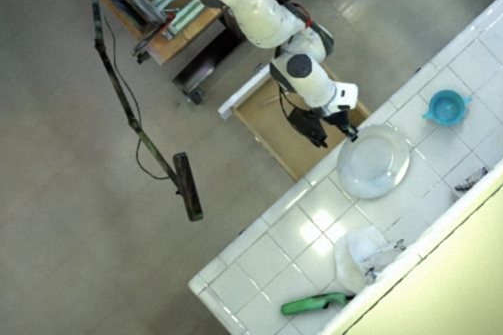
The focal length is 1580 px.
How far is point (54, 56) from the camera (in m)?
5.258
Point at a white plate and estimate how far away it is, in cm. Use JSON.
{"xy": [384, 150], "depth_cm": 423.2}
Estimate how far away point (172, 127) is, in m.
5.218
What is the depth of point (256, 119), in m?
4.480
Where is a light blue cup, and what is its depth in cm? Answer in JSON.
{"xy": [450, 102], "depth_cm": 429.5}
